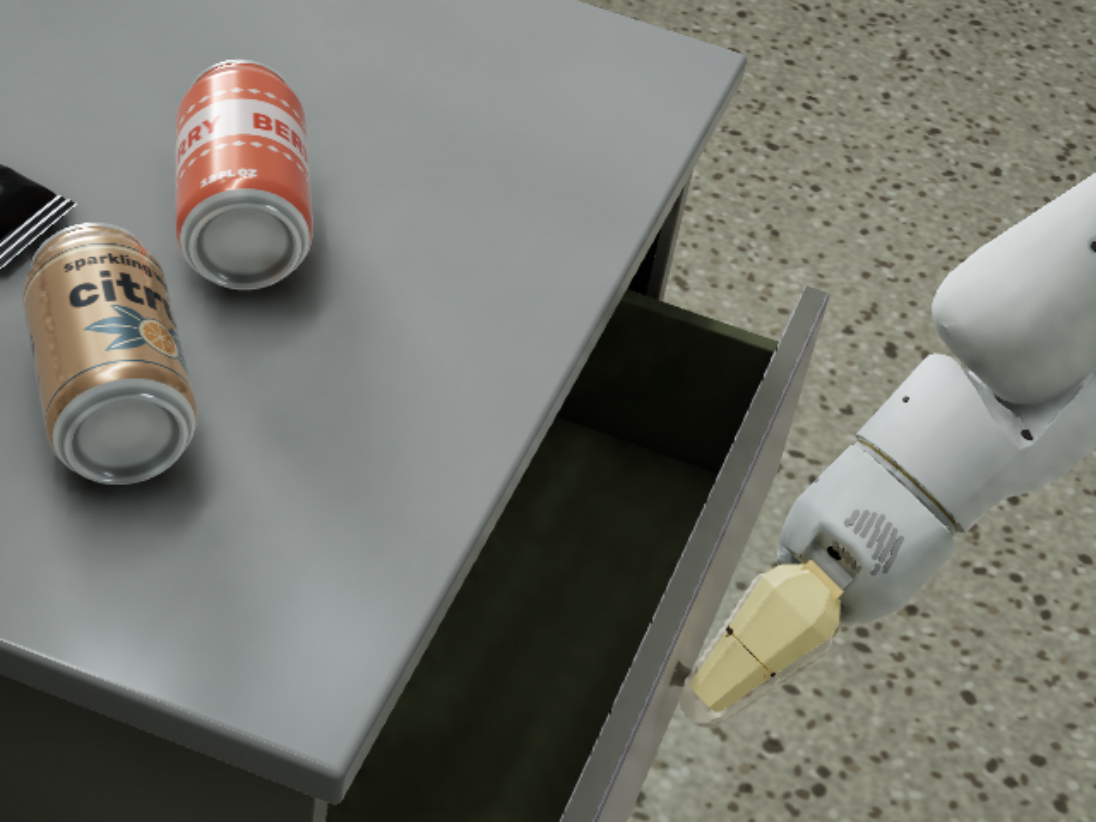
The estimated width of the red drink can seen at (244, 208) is 0.06 m.
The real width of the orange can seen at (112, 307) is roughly 0.06 m.
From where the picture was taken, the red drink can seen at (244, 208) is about 1.07 m away.
